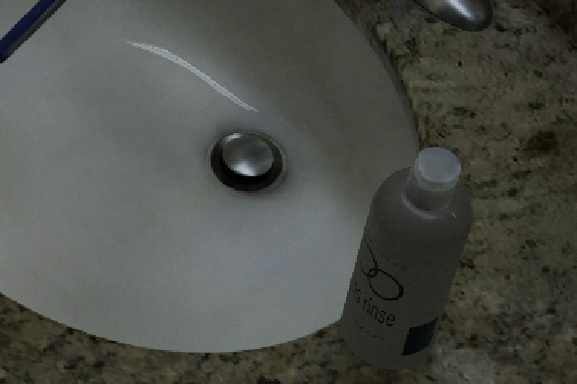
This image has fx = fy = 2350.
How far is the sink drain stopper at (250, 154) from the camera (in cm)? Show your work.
True size ≈ 3.5 cm
Edges: (229, 175), (263, 142)
Size in the image = √((263 - 229)² + (175 - 142)²) = 47 px
Depth = focal length × true size / size in the image = 2350 × 3.5 / 47 = 175.0 cm
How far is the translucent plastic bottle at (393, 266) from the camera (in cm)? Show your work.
True size ≈ 5.5 cm
Edges: (357, 255), (451, 285)
Size in the image = √((451 - 357)² + (285 - 255)²) = 99 px
Depth = focal length × true size / size in the image = 2350 × 5.5 / 99 = 130.6 cm
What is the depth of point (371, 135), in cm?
163.3
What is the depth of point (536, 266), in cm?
143.6
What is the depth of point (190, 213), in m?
1.624
